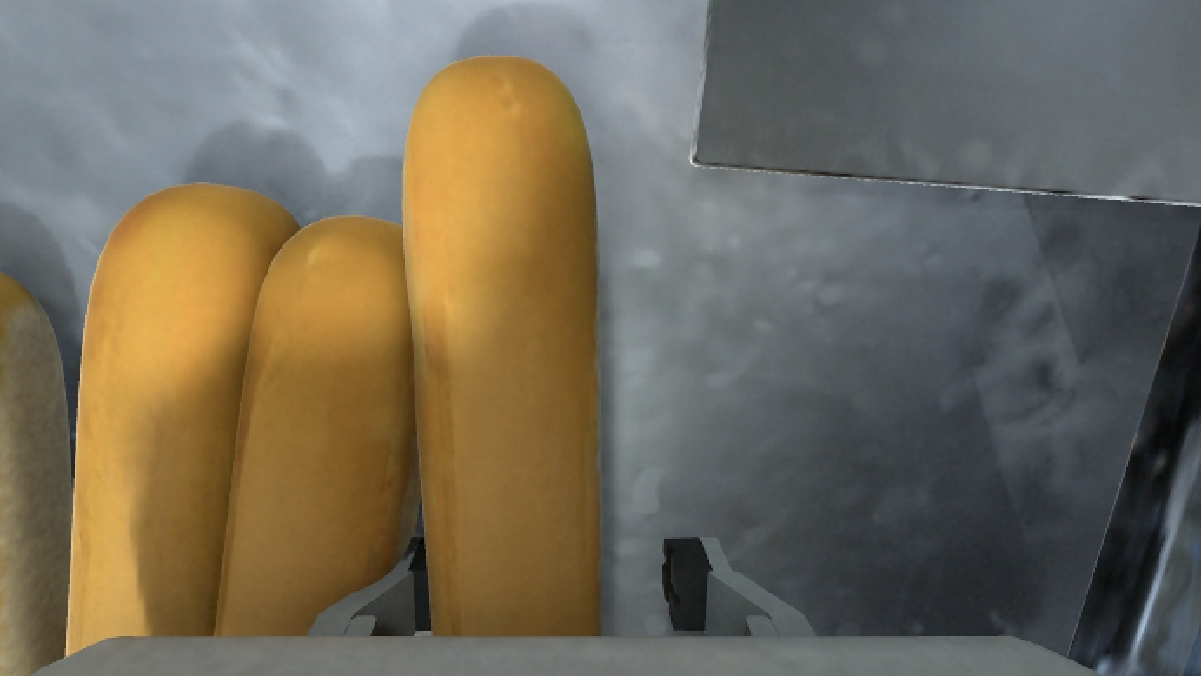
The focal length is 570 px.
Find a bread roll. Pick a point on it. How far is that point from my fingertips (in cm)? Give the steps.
Where the fingertips would meet: pixel (560, 555), depth ≈ 16.7 cm
Bread roll: pixel (541, 567), depth ≈ 13.2 cm
Ahead = object depth - fingertip depth = 13.2 - 16.7 = -3.5 cm
Right of the fingertips ≈ -0.5 cm
Down from the fingertips ≈ -1.2 cm
Total distance = sqrt(ahead^2 + right^2 + down^2) = sqrt((-3.5)^2 + (-0.5)^2 + (-1.2)^2) = 3.7 cm
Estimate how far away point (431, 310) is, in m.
0.123
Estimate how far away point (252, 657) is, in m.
0.108
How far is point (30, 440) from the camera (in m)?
0.151
